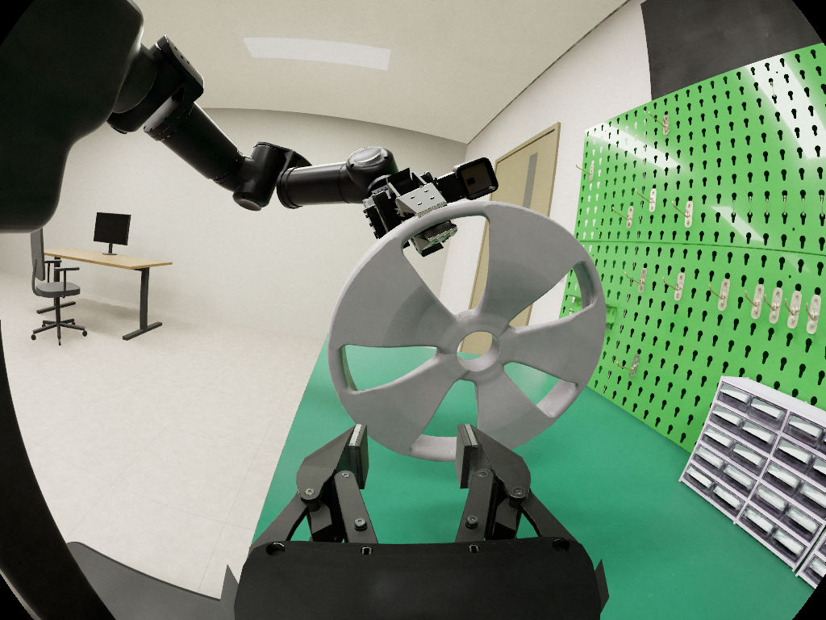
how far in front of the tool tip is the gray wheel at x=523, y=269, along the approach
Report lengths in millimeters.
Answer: 144 millimeters.
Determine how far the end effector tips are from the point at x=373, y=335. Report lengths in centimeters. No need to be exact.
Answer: 15 centimeters.
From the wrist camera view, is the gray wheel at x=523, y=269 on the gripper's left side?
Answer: No.
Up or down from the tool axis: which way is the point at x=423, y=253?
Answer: Up.
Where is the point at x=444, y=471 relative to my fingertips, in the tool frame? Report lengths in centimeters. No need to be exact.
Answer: Right: 5 centimeters, down: 23 centimeters, forward: 28 centimeters.
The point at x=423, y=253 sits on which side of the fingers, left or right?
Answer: Right.
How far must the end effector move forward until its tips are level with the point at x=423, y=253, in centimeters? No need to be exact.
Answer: 23 centimeters.
